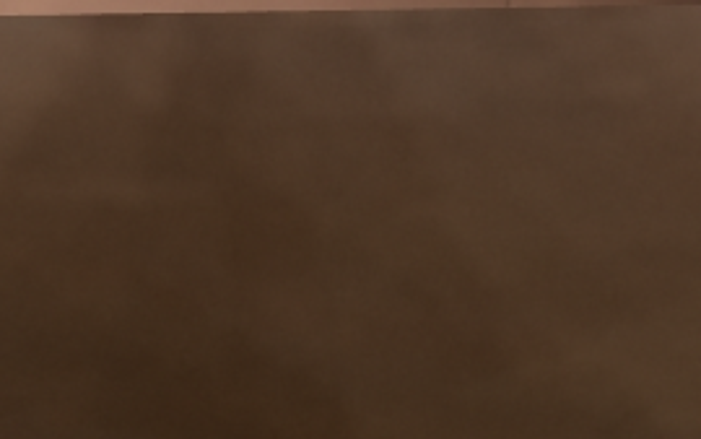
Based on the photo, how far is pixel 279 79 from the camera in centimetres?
11.0

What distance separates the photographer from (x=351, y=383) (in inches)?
2.18

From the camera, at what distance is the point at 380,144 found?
9.1cm

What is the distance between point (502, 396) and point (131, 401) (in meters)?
0.021

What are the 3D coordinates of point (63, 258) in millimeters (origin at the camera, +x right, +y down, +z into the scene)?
(-21, 3, 68)

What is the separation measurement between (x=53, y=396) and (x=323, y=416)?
16 millimetres

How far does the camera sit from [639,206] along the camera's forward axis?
0.080m

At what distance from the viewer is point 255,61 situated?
11.6cm

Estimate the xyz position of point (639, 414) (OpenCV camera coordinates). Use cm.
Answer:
(1.6, 1.1, 5.4)

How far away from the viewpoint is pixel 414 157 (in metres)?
0.088

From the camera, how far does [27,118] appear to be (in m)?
0.096

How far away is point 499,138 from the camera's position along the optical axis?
0.093 m

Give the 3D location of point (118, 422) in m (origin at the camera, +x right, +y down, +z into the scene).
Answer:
(-0.013, 0.011, 0.051)

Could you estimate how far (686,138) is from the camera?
95 mm
